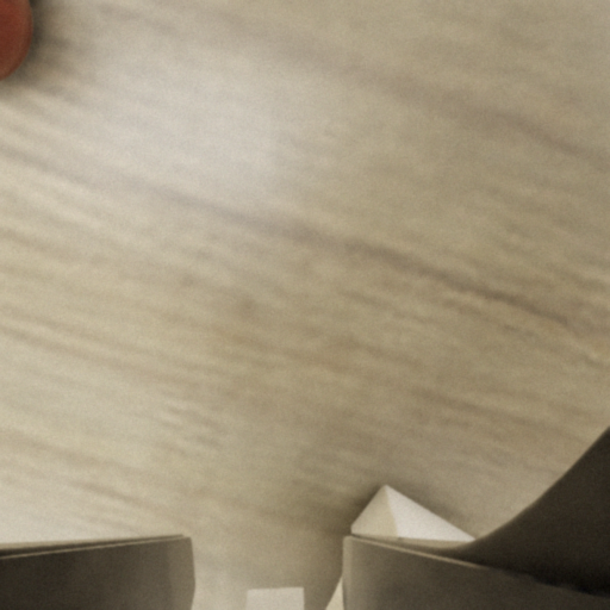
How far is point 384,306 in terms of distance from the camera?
12.2 cm

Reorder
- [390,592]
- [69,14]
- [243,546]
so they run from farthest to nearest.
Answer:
[243,546] > [69,14] > [390,592]

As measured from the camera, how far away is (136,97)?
112 millimetres

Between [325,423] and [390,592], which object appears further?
[325,423]

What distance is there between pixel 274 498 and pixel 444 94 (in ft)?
0.312

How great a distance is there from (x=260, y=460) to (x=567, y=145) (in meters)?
0.094

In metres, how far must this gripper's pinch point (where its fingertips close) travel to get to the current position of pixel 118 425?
0.049

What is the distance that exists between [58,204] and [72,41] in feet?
0.103

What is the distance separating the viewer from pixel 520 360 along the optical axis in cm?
12.5

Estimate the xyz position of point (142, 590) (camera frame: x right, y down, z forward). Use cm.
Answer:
(-2.0, 3.5, 6.9)

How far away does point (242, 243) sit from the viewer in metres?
0.119

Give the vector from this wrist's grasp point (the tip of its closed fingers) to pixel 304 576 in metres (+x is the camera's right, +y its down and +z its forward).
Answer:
(0.006, 0.021, 0.038)

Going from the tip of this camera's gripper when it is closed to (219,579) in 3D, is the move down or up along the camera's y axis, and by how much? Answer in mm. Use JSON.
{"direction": "down", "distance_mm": 22}

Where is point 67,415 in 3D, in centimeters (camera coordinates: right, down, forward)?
(-5.3, 2.5, 12.6)

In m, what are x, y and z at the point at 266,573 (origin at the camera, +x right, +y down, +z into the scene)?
(-0.009, 0.064, 0.136)

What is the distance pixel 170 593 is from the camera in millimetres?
82

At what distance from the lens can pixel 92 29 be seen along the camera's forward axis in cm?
10.9

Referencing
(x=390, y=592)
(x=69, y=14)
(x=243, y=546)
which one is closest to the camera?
(x=390, y=592)

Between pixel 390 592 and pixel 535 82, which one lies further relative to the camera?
pixel 535 82

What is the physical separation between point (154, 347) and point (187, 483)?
1.30 inches

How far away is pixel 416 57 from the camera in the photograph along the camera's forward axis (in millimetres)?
111

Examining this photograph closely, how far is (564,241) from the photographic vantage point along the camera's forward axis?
0.391 ft

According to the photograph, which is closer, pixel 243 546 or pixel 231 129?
pixel 231 129

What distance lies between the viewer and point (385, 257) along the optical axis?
0.392ft

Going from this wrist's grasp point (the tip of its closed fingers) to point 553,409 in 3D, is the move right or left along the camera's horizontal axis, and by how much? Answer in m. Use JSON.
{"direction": "right", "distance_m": 0.062}

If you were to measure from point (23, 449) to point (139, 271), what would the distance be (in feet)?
0.164

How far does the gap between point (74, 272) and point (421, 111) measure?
3.09 inches
